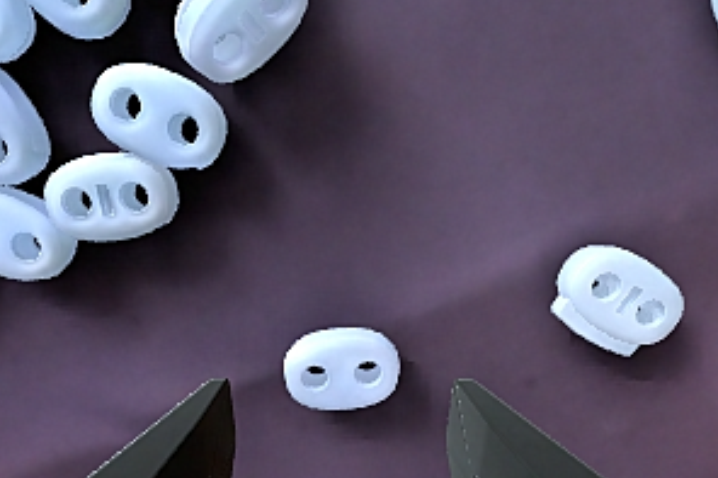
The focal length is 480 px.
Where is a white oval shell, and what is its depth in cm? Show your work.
Position in the image: (314, 391)
Edges: (284, 368), (400, 368)
Span in pixels = 400 - 284 = 116 px
Physical span ≈ 2.2 cm
Depth = focal length × physical span / span in pixels = 480 × 2.2 / 116 = 9.1 cm
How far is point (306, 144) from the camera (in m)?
0.089
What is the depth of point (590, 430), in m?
0.103
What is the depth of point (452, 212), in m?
0.092
